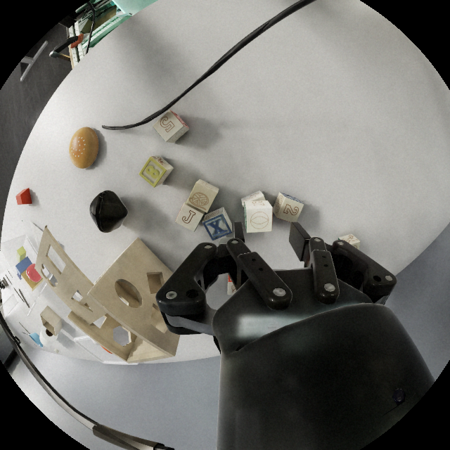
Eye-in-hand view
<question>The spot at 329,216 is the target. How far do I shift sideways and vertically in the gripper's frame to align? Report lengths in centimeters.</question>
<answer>12.7 centimeters to the right / 1.6 centimeters down</answer>
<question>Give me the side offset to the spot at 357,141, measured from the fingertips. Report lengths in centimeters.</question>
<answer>16.6 centimeters to the right</answer>
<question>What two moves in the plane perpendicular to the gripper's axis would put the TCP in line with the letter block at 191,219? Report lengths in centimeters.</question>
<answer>8.5 centimeters to the left / 1.3 centimeters down</answer>
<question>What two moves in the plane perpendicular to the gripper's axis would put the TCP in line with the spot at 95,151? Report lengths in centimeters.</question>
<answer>24.7 centimeters to the left / 9.4 centimeters up</answer>
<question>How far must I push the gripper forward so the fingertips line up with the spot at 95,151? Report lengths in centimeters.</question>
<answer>Approximately 8.4 centimeters</answer>
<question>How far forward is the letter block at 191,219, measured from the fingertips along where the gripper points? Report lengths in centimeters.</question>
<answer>Approximately 6.1 centimeters</answer>
